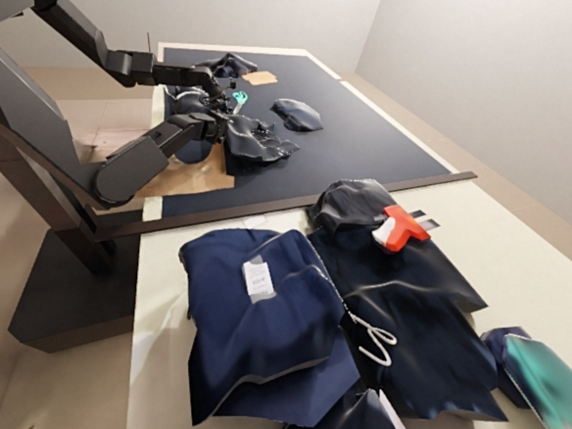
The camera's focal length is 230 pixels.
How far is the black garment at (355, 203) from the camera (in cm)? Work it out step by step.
Physical size: about 26.4 cm
Edges: (307, 216), (390, 195)
Size in the image = sqrt((390 - 307)^2 + (216 - 195)^2) = 86 px
Depth = focal length * physical size / size in the image = 230 * 26.4 / 86 = 70.6 cm
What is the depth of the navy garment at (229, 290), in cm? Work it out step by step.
Physical size: about 24.8 cm
Edges: (201, 234), (275, 378)
Size in the image = sqrt((275 - 201)^2 + (378 - 234)^2) = 162 px
Depth = focal length * physical size / size in the image = 230 * 24.8 / 162 = 35.2 cm
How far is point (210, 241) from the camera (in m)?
0.43
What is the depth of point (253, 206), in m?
0.72
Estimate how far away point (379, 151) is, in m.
1.05
